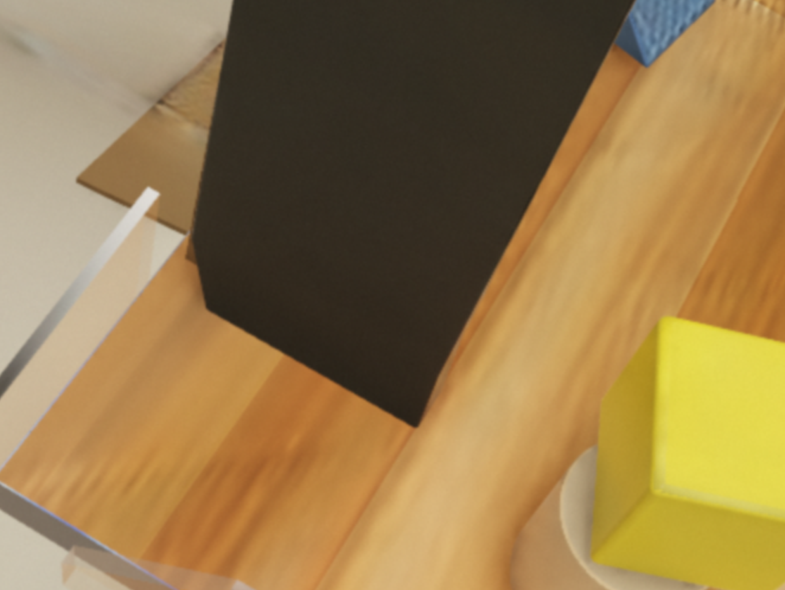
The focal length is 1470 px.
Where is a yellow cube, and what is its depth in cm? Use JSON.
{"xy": [678, 429], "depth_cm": 20.5}
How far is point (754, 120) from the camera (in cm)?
31.6
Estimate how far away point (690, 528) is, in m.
0.209
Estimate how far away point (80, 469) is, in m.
0.244
